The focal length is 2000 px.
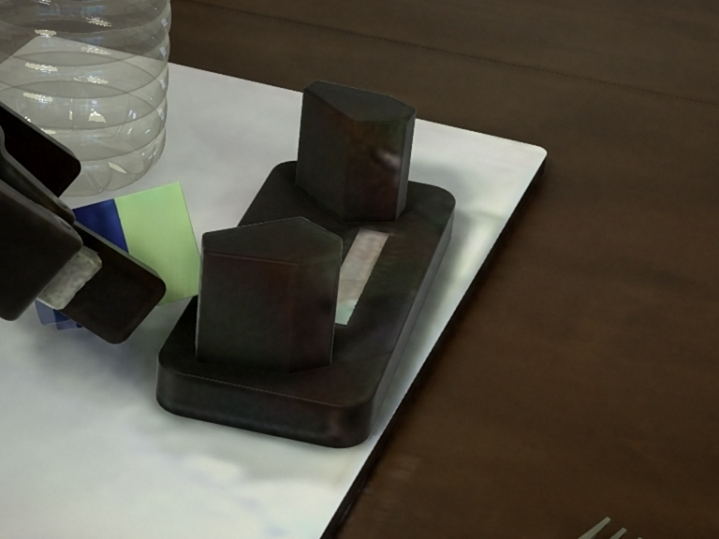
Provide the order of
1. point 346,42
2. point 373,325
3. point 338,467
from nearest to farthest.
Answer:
1. point 338,467
2. point 373,325
3. point 346,42

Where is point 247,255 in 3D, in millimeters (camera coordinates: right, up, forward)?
(-29, 4, 526)

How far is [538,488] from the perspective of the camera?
0.54m

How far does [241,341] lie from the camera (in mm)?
538

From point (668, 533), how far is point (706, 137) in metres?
0.26

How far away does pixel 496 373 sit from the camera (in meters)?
0.59

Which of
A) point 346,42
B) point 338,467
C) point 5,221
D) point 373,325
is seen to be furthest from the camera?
point 346,42

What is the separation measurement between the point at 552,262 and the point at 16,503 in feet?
0.72

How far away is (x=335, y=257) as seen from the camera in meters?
0.53

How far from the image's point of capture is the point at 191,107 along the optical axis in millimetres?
714

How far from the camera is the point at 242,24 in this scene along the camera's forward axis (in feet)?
2.63

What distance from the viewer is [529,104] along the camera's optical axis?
2.496ft

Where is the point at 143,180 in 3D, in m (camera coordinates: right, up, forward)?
(-0.071, 0.030, 0.662)

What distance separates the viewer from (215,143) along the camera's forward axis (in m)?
0.69

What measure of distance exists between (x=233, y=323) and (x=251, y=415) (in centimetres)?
2.6

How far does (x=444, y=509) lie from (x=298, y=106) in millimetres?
233

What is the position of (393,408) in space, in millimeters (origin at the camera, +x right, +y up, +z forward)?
(10, -39, 557)

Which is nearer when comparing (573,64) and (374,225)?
(374,225)

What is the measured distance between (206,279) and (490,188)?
17.6 cm

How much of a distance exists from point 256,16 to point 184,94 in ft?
0.32

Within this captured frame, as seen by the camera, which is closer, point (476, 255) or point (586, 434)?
point (586, 434)

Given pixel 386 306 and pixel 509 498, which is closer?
pixel 509 498

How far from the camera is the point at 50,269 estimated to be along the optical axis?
48.3 centimetres
